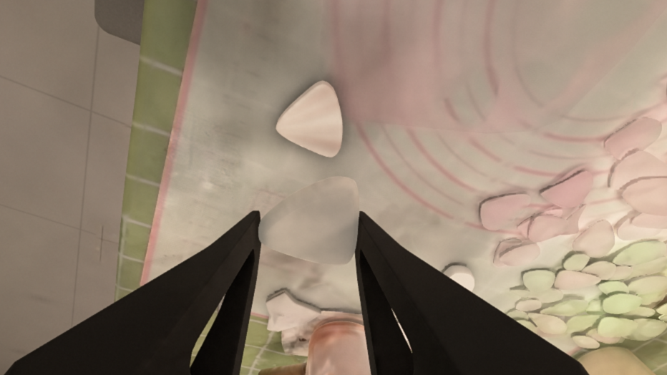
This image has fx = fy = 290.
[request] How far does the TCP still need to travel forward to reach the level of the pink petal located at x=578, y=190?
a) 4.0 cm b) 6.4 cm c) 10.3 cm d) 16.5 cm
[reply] b
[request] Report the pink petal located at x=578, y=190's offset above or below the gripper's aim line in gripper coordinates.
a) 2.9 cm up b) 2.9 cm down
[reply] b
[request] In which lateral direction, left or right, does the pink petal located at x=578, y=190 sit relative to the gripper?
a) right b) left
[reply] a
